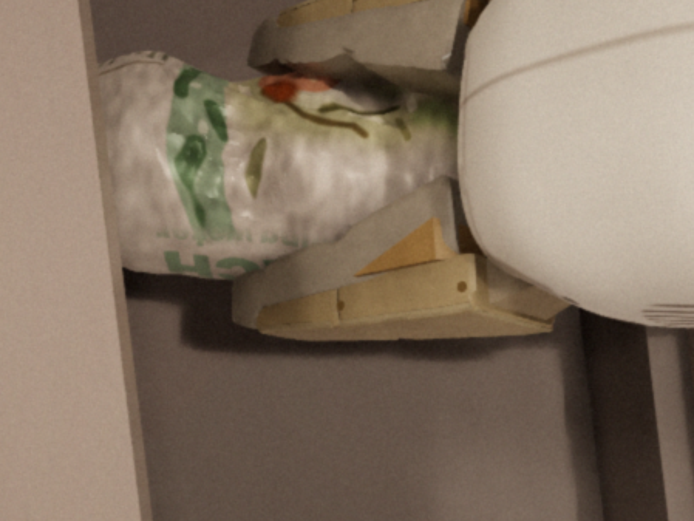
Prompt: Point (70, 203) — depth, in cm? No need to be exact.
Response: 16

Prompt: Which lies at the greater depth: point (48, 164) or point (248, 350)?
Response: point (248, 350)

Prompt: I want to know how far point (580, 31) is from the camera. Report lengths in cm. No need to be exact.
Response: 18

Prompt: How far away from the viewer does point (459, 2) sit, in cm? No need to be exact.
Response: 23

